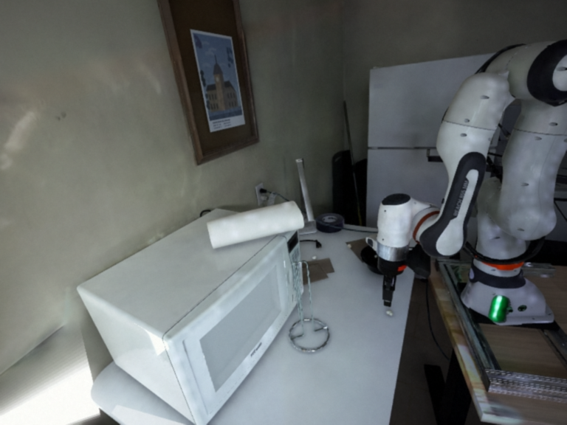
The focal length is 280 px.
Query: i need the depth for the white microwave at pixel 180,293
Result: From where the picture was taken, the white microwave at pixel 180,293 is about 0.654 m away.
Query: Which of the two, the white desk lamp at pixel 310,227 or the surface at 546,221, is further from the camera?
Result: Between the white desk lamp at pixel 310,227 and the surface at 546,221, the one lying at greater depth is the white desk lamp at pixel 310,227.
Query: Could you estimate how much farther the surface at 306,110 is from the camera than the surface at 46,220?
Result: How much farther the surface at 306,110 is than the surface at 46,220 from the camera: 1.242 m.
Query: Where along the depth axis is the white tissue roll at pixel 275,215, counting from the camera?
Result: The white tissue roll at pixel 275,215 lies at roughly 0.834 m from the camera.
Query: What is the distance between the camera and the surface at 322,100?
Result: Relative to the camera, the surface at 322,100 sits at a depth of 2.168 m.
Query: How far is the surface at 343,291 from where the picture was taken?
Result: From the viewpoint of this photo, the surface at 343,291 is 1.052 m away.
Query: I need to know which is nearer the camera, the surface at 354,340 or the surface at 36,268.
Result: Between the surface at 354,340 and the surface at 36,268, the one that comes first in depth is the surface at 36,268.
